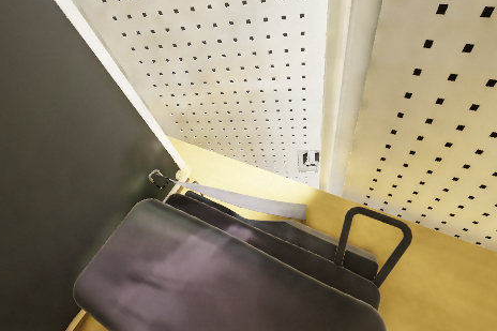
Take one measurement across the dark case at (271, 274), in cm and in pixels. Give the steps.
Actual size: about 45.4 cm
Edges: (103, 244), (381, 295)
Apparent size = sqrt((381 - 103)^2 + (295 - 244)^2) = 283 px
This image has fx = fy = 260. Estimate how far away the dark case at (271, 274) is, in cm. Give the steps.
Depth = focal length * actual size / apparent size = 260 * 45.4 / 283 = 41.7 cm
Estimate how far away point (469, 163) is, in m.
0.40
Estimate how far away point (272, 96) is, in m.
0.72
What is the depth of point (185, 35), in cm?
60.2
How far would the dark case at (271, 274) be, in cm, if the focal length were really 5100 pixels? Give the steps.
Depth = focal length * actual size / apparent size = 5100 * 45.4 / 283 = 818.2 cm
